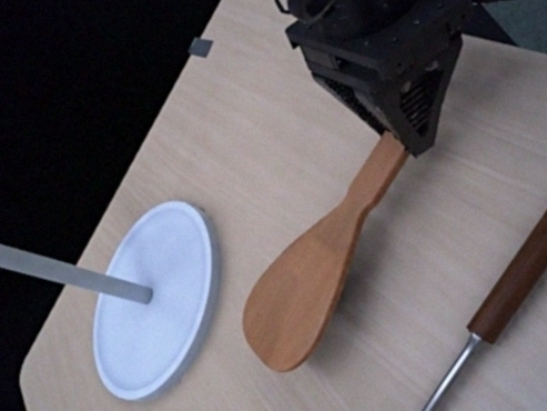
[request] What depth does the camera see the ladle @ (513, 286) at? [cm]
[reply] 32.8 centimetres
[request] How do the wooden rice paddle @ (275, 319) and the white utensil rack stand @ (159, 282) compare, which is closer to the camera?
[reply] The wooden rice paddle
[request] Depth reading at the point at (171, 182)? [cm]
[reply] 67.1 centimetres
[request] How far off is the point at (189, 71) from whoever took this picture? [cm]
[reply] 73.2 centimetres
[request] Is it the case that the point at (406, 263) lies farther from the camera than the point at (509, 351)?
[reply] Yep
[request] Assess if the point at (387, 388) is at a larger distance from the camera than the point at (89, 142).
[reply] Nope
